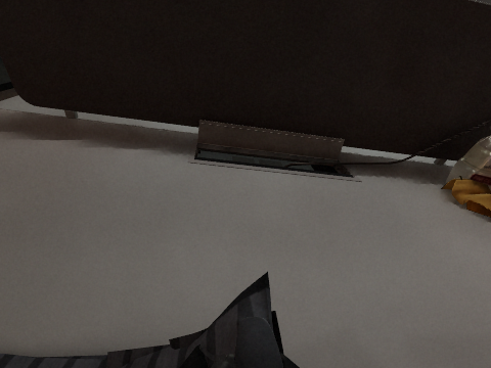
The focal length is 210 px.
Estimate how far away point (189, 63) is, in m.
0.46
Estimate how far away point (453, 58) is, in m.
0.47
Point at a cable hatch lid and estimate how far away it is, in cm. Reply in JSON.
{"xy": [324, 146], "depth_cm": 54.6}
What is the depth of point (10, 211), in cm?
27.6
